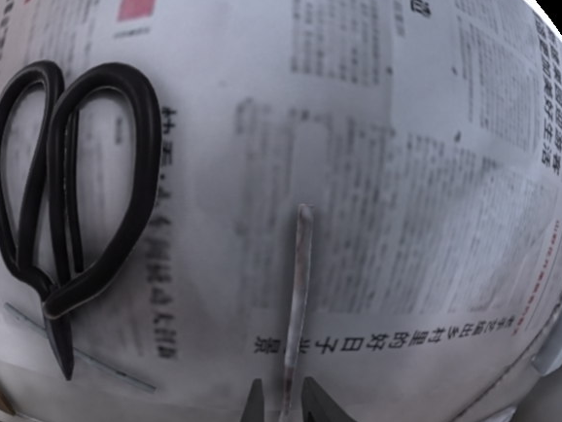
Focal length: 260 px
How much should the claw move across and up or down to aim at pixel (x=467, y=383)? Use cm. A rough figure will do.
16 cm right and 5 cm down.
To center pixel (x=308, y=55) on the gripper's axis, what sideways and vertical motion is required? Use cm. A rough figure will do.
1 cm right and 13 cm up.
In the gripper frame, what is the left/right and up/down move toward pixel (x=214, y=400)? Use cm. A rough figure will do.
3 cm left and 3 cm down.
